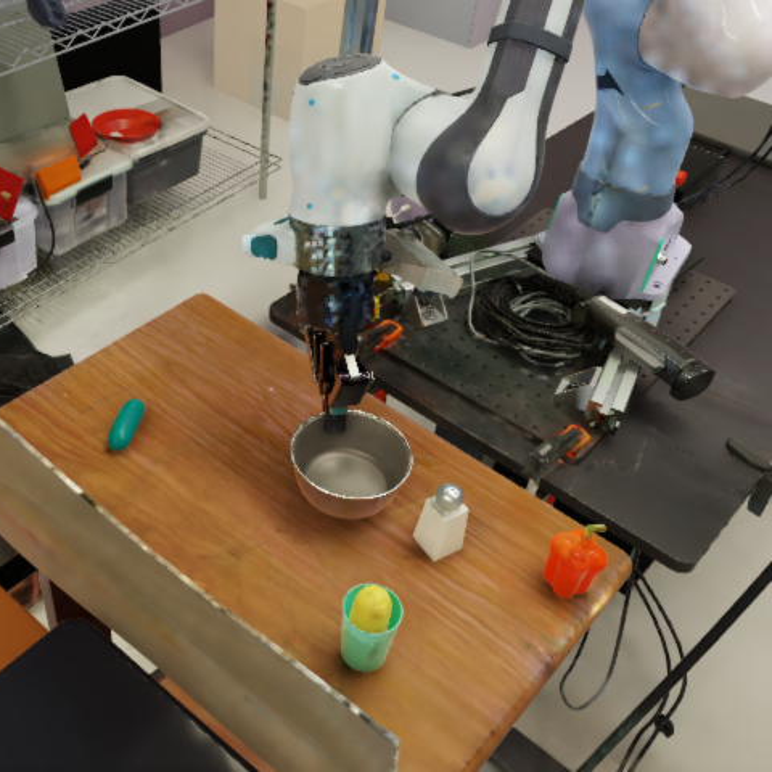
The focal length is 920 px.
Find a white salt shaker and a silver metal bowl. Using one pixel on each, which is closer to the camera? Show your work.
White salt shaker: pixel (443, 531), depth ≈ 84.7 cm
Silver metal bowl: pixel (372, 447), depth ≈ 94.7 cm
Comparison: 84.7 < 94.7
Closer: white salt shaker
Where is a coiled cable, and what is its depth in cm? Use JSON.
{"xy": [554, 311], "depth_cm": 121.2}
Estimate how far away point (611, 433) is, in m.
1.055
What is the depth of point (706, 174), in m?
1.464
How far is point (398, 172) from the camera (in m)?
0.796
